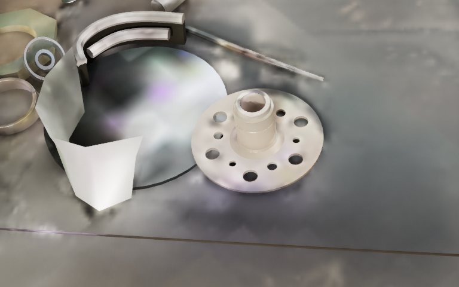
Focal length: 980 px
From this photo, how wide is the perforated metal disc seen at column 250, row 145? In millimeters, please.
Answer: 101
